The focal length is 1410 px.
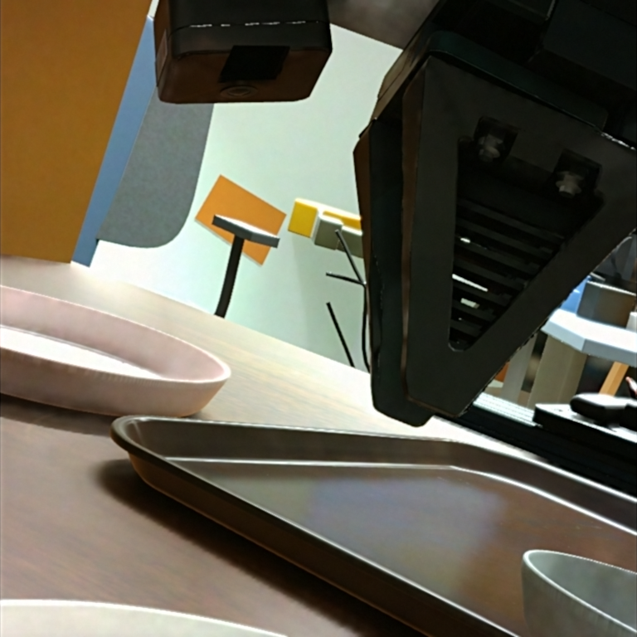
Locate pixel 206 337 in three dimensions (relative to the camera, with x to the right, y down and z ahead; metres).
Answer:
(-0.076, 0.013, 0.965)

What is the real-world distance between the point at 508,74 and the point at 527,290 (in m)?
0.051

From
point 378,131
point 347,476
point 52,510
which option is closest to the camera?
point 378,131

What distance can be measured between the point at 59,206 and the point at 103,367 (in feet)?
1.454

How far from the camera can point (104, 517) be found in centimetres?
47.4

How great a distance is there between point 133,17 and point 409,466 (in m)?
0.569

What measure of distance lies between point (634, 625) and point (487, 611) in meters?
0.049

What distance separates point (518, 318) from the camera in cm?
33.3

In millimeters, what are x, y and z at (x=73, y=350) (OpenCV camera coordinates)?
(-129, 17, 745)

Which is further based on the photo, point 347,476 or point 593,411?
point 593,411

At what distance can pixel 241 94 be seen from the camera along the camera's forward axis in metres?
0.375

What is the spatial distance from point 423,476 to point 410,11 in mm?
351

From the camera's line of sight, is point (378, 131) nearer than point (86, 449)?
Yes

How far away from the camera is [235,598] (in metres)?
0.428

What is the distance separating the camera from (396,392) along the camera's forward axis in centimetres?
36.2

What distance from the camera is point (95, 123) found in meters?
1.136

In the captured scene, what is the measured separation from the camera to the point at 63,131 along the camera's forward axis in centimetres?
111.2

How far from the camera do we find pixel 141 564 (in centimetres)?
43.5

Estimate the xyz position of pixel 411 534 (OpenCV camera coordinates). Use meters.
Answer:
(0.037, 0.085, 0.558)

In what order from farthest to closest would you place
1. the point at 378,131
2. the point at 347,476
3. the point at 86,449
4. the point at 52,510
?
the point at 347,476 > the point at 86,449 > the point at 52,510 > the point at 378,131

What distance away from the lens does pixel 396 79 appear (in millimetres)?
368

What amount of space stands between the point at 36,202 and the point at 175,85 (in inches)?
30.61

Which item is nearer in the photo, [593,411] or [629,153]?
[629,153]
